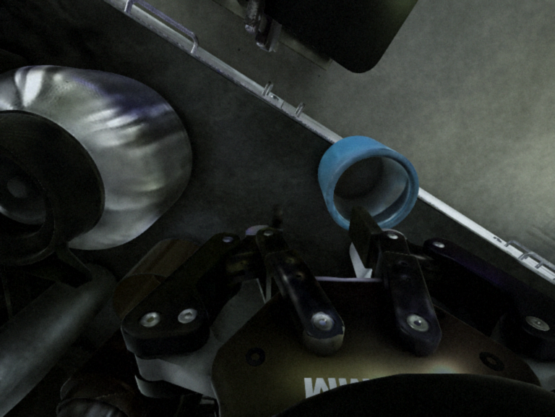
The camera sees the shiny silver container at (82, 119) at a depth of 18.6 cm.
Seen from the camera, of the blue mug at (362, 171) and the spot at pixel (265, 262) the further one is the blue mug at (362, 171).
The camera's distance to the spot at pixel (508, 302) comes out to 8.4 cm.
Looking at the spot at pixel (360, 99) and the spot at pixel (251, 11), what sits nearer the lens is the spot at pixel (251, 11).
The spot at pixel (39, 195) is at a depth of 19.1 cm.
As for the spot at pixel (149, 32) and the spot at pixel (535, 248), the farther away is the spot at pixel (535, 248).
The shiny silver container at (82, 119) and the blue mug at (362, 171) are 27.2 cm apart.
